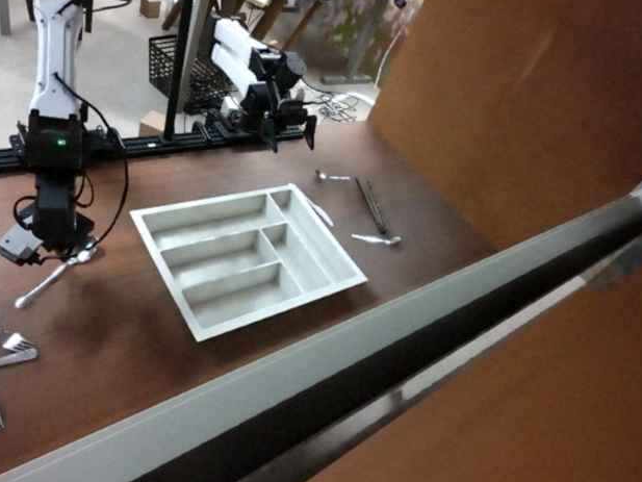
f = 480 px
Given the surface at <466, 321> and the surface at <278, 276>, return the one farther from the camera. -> the surface at <278, 276>
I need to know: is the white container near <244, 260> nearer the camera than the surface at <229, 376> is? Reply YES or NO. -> NO
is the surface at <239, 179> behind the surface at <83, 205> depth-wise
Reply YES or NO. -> YES
